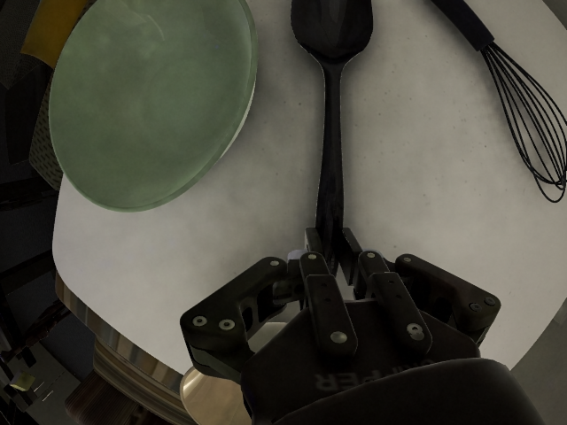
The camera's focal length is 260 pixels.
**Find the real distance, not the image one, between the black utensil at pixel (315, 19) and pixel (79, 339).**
203.6 cm

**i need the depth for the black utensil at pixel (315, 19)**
14.1 cm

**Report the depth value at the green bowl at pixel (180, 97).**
17.6 cm

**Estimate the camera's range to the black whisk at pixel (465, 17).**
11.9 cm

